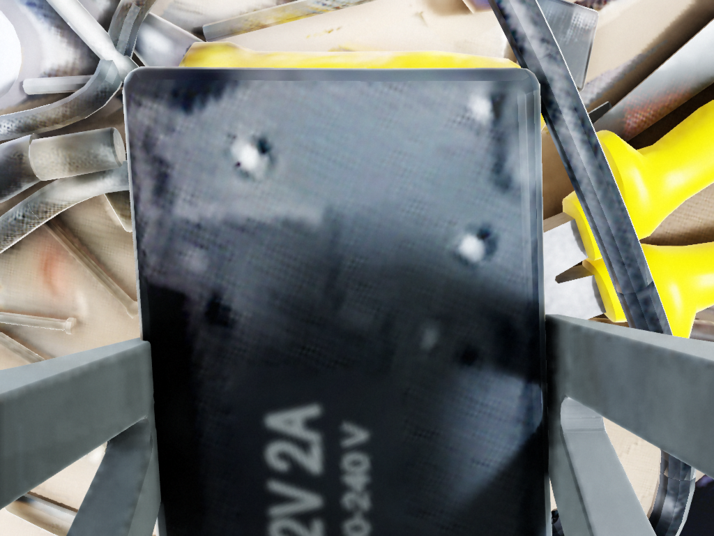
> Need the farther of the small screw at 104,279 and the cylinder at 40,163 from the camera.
The small screw.
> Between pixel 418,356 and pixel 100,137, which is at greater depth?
Pixel 100,137.
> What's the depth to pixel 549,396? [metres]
0.105 m.
